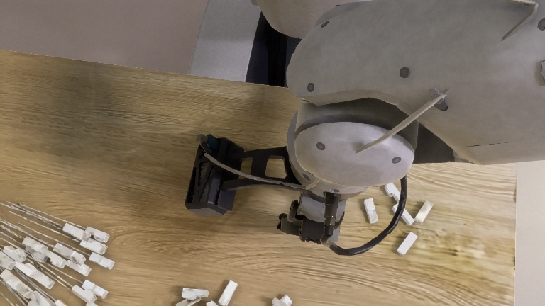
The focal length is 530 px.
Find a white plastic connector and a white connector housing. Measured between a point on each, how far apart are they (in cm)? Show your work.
White plastic connector: pixel (370, 213), depth: about 58.5 cm
White connector housing: pixel (199, 293), depth: about 54.7 cm
Offset in the image plane: about 20.0 cm
Depth offset = 58.5 - 54.7 = 3.8 cm
Straight-line distance = sqrt(offset in the image plane^2 + depth offset^2) = sqrt(20.0^2 + 3.8^2) = 20.4 cm
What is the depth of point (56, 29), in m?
1.65
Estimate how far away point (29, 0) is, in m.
1.70
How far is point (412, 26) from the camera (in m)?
0.26
